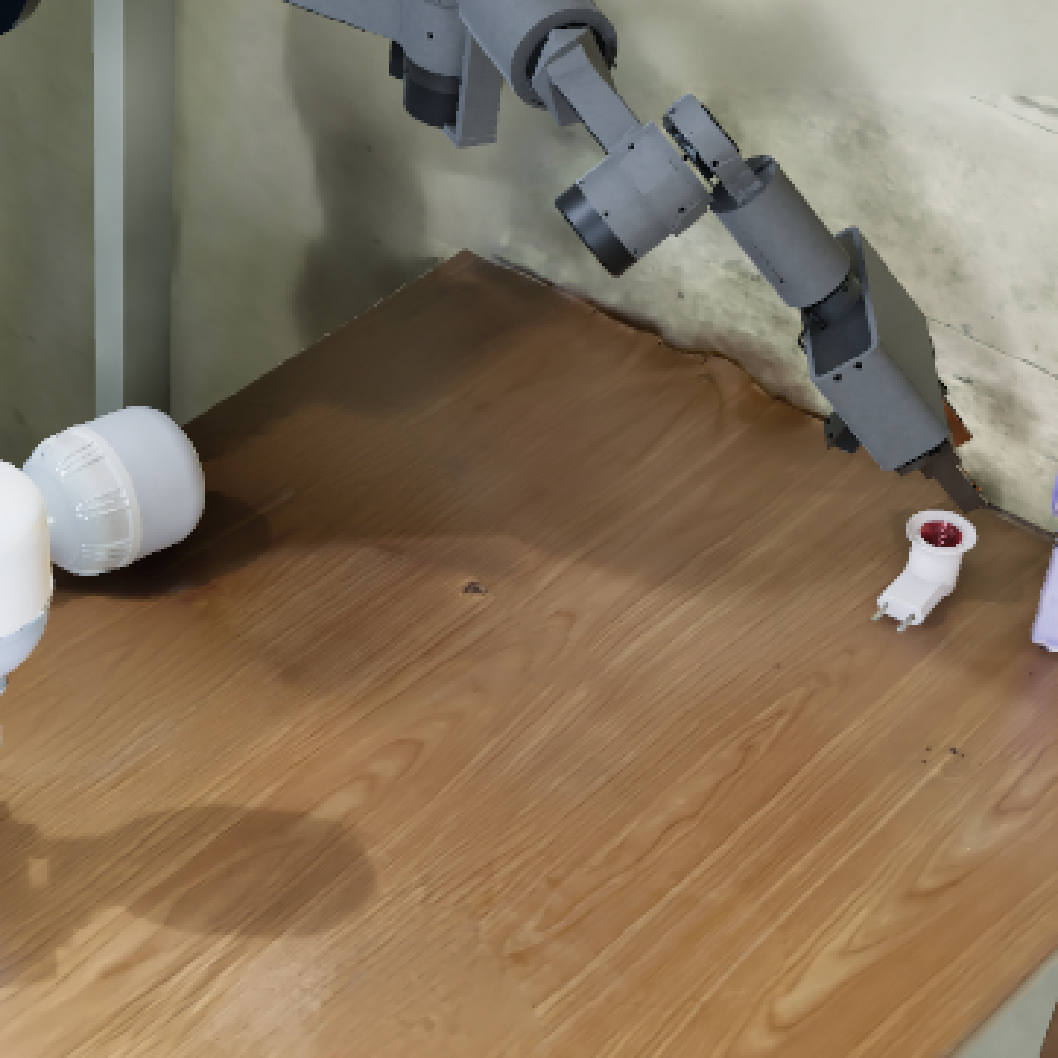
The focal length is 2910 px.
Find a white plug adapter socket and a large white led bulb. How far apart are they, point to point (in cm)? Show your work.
White plug adapter socket: pixel (916, 588), depth ≈ 188.4 cm
Large white led bulb: pixel (118, 469), depth ≈ 185.0 cm
Offset across the image ≈ 52.2 cm
Depth offset = 188.4 - 185.0 = 3.4 cm
Straight-line distance = √(offset across the image² + depth offset²) = √(52.2² + 3.4²) = 52.3 cm
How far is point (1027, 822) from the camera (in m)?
1.746
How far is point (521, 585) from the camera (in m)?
1.906
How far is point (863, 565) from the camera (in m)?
1.926
